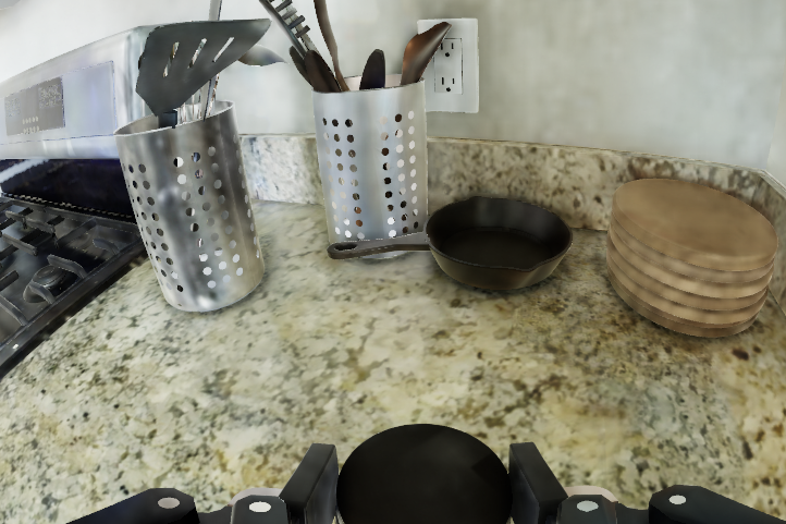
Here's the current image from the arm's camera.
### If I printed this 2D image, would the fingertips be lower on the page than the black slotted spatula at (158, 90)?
Yes

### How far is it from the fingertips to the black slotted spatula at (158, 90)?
28.1 centimetres

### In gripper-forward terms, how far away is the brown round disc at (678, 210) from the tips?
22.8 centimetres

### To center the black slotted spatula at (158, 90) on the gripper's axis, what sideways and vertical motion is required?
18.5 centimetres left and 18.2 centimetres up

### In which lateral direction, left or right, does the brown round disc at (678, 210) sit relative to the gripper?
Right

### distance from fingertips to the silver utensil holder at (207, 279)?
30.7 centimetres

